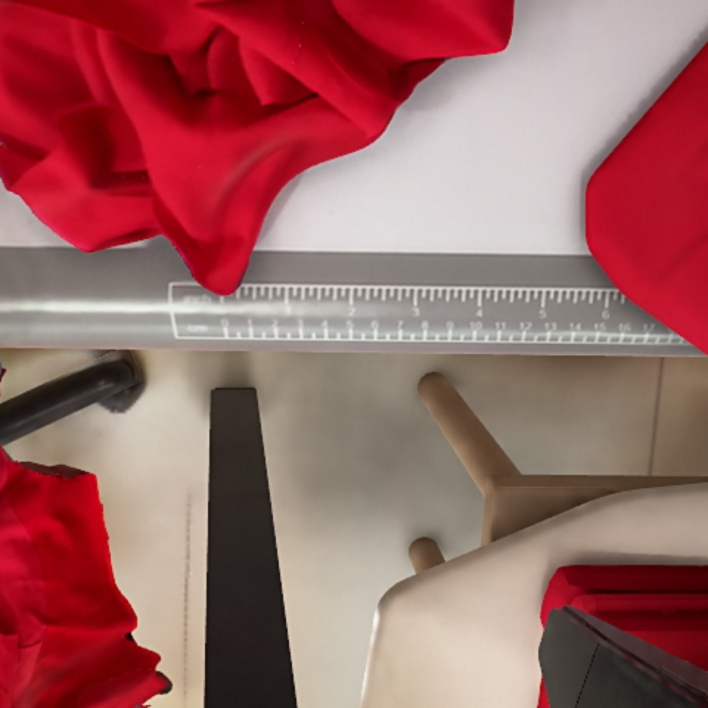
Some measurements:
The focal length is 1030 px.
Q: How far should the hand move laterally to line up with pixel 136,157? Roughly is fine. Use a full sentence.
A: The off-center distance of pixel 136,157 from the gripper centerline is 4 cm to the left.
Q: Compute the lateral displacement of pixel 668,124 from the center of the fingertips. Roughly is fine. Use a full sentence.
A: The left/right gap between the gripper fingers and pixel 668,124 measures 16 cm to the right.
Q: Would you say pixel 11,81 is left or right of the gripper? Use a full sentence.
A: The side of the gripper that pixel 11,81 is on is the left.
